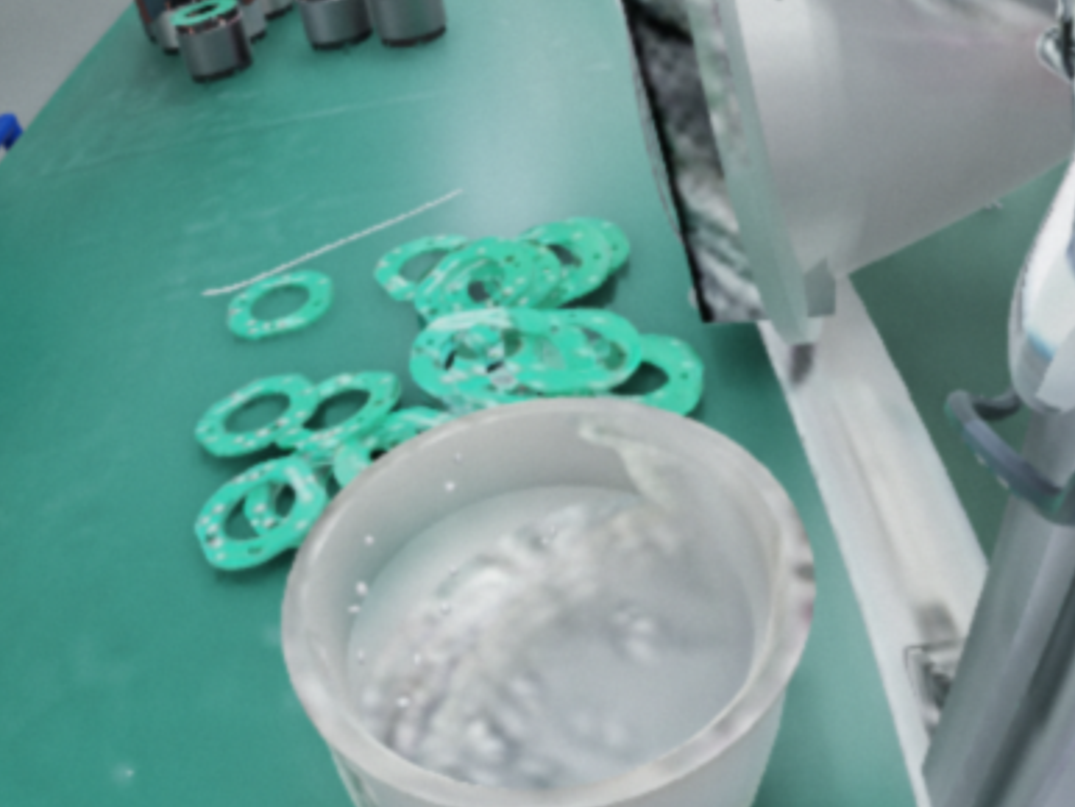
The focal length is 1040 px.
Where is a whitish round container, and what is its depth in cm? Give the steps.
Location: (491, 699)
Opposite edges: (312, 722), (815, 579)
Size in the image = sqrt((815 - 312)^2 + (722 - 579)^2) = 523 px
Real size: about 8.2 cm
Distance from the camera = focal length * real size / size in the image = 1040 * 8.2 / 523 = 16.3 cm
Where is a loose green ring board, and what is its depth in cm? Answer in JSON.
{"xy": [463, 365], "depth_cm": 31.7}
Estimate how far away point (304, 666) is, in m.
0.163
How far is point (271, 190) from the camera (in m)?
0.468
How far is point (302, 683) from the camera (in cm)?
16.1
